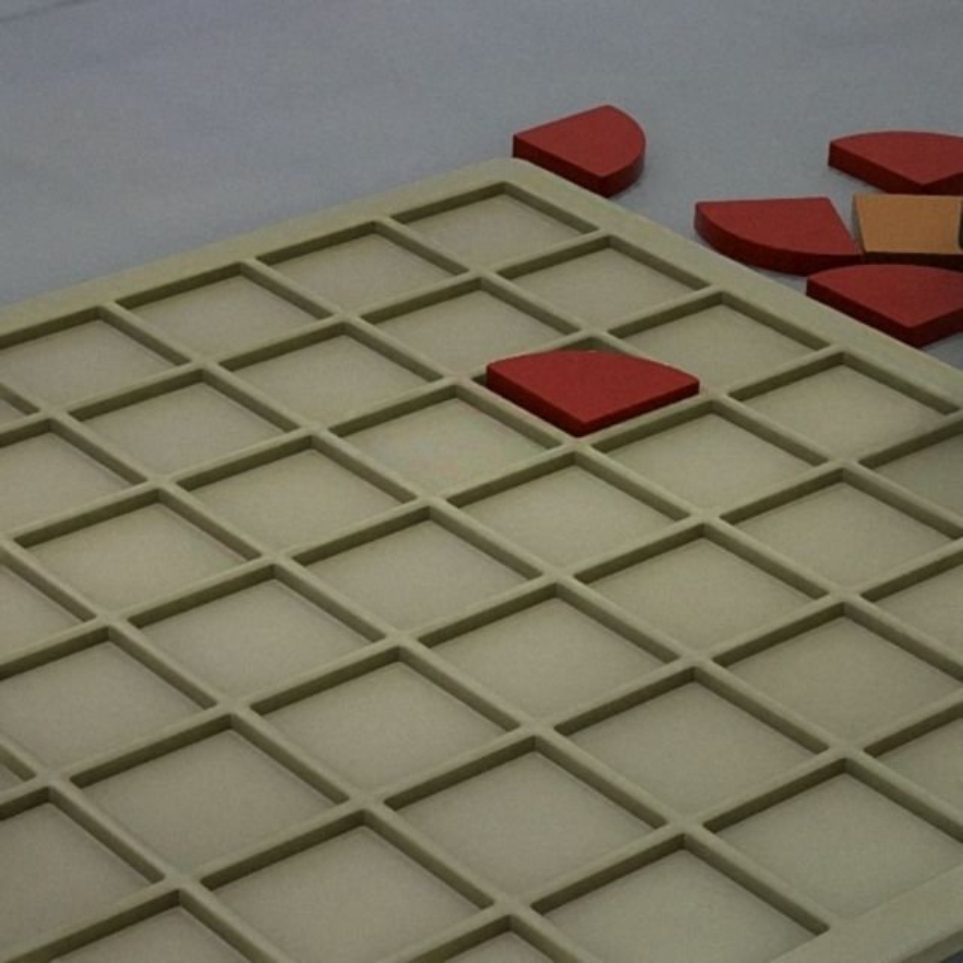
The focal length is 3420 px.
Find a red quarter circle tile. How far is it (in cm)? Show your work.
Pixel: (759, 232)
Edge pixels: (705, 240), (851, 235)
Size in the image = sqrt((851 - 705)**2 + (240 - 235)**2) = 146 px
Real size ~ 2.6 cm
Distance = focal length * real size / size in the image = 3420 * 2.6 / 146 = 60.9 cm
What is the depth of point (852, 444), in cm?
53.2
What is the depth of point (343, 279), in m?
0.579
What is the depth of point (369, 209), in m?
0.598
